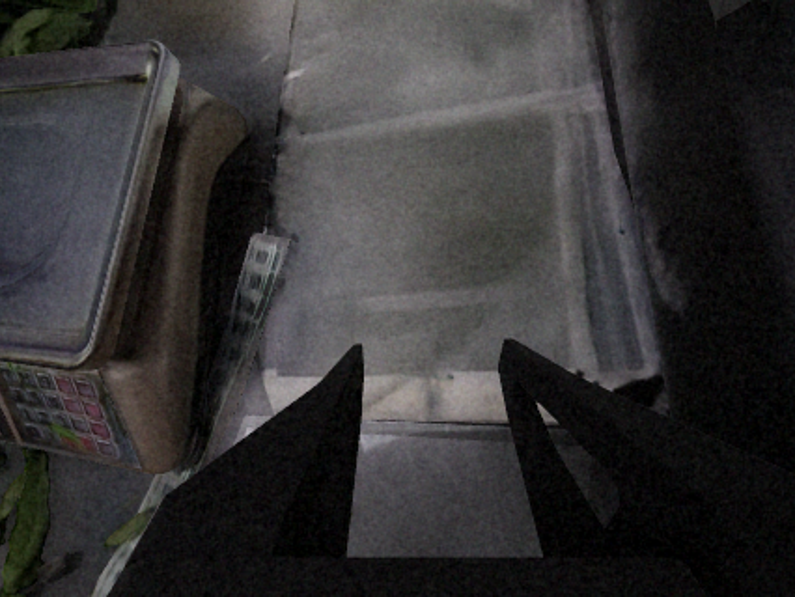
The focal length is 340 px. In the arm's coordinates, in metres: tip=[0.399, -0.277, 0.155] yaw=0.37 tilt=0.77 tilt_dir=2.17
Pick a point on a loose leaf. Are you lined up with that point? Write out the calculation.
Loose leaf: at (19, 573)
Where the gripper would land, going straight down: (453, 361)
Offset right in the picture ≈ -0.385 m
Offset up in the picture ≈ -0.183 m
Picture right, in the arm's axes = (cos(yaw), sin(yaw)) = (cos(0.37), sin(0.37)) = (0.932, 0.362)
Picture up, in the arm's axes = (-sin(yaw), cos(yaw)) = (-0.362, 0.932)
Move = offset right × picture right + offset up × picture up = -0.385 × (0.932, 0.362) + (-0.183) × (-0.362, 0.932) = (-0.293, -0.310) m
Goal = tip + move = (0.399, -0.277) + (-0.293, -0.310) = (0.106, -0.587) m
Distance to move = √((-0.293)² + (-0.310)²) = 0.427 m
Lined up (within 0.02 m)? 0.427 ≥ 0.02, so no
